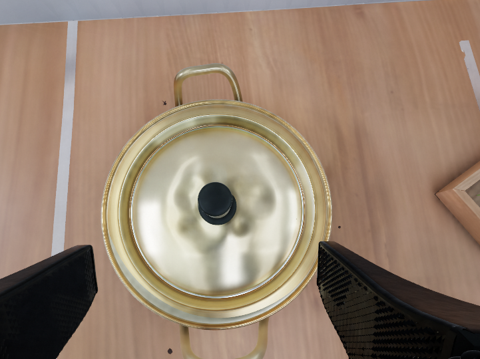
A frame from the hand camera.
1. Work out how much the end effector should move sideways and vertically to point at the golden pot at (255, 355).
Right 23 millimetres, down 78 millimetres.
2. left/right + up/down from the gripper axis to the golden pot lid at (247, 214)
Right 20 millimetres, down 13 millimetres.
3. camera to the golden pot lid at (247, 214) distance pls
About 204 millimetres.
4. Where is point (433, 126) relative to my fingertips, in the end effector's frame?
Right 220 millimetres, up 42 millimetres, forward 201 millimetres.
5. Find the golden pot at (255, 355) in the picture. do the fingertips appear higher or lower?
Higher.
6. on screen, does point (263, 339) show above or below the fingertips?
Below.
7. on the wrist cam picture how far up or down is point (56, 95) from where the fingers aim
Up 74 millimetres.
